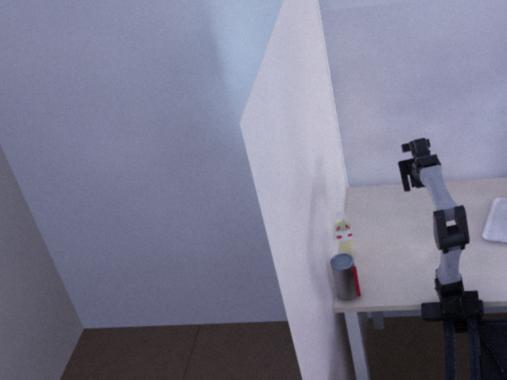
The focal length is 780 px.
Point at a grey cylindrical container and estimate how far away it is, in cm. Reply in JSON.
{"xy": [340, 266], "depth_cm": 259.1}
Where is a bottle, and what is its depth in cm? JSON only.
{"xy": [345, 228], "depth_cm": 276.5}
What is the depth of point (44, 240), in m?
3.539
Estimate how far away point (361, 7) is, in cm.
276.0
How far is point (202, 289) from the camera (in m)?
3.631
